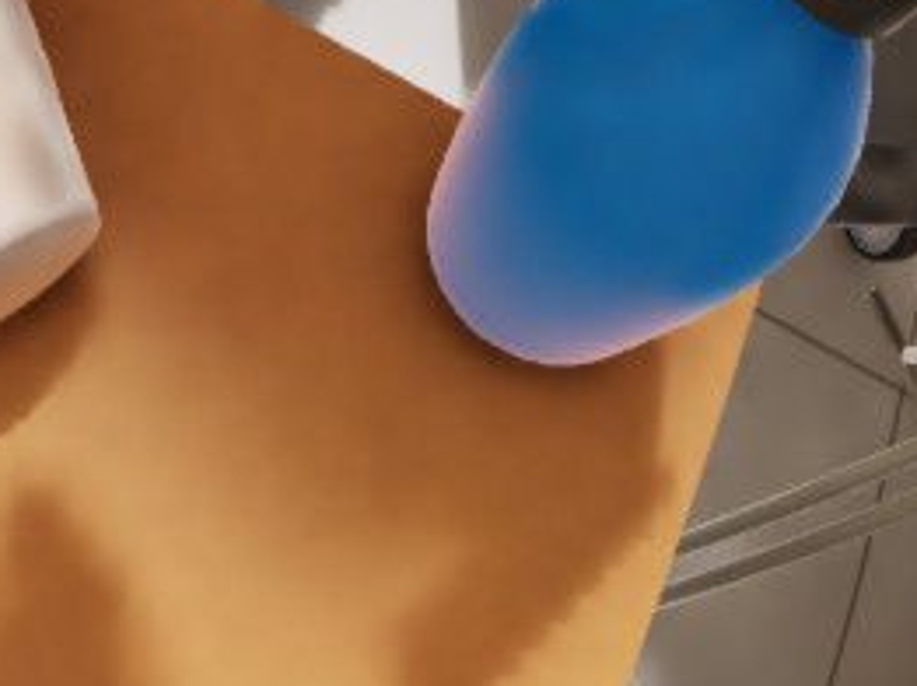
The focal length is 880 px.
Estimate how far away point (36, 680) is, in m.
0.17
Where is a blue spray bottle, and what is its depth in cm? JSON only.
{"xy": [656, 54], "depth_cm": 14.6}
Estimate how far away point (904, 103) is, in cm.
64.6
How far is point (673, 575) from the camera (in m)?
0.87
